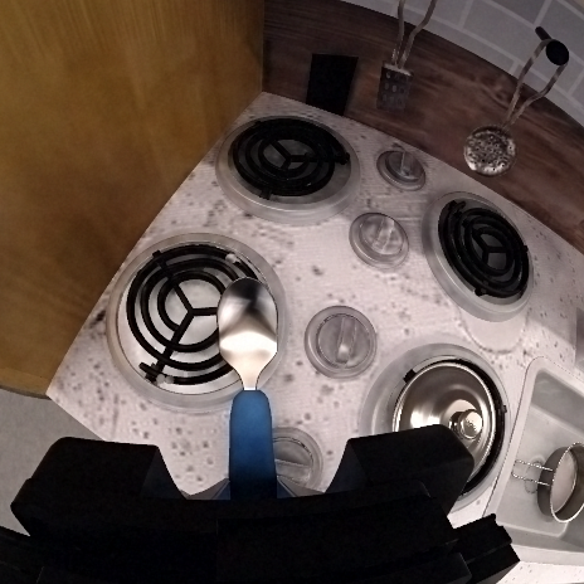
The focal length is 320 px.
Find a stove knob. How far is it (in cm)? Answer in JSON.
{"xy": [341, 346], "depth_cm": 20.3}
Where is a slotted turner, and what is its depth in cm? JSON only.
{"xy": [399, 69], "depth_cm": 20.0}
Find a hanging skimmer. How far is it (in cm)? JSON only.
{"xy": [492, 131], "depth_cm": 19.1}
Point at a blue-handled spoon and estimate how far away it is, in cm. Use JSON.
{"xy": [248, 307], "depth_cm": 15.7}
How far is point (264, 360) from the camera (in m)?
0.152
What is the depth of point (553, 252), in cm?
26.0
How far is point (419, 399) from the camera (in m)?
0.181
